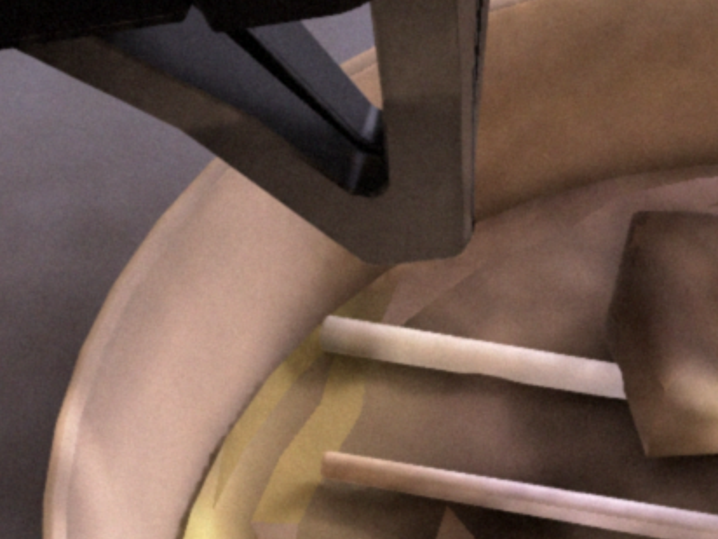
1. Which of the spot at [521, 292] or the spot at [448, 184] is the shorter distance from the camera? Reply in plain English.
The spot at [448, 184], by the look of it.
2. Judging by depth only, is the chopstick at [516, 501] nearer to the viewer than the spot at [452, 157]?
No.
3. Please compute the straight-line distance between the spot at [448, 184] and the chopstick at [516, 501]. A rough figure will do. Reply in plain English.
approx 4 inches
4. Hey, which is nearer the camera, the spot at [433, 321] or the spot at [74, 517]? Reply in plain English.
That's the spot at [74, 517].
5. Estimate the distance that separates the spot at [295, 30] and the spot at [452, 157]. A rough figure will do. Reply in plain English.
Somewhere around 1 inch.
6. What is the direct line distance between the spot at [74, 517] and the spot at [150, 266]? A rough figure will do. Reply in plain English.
Close to 2 inches.
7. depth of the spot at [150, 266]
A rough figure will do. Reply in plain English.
Around 16 inches.
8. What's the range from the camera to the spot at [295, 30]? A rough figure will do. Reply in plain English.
Roughly 13 inches.
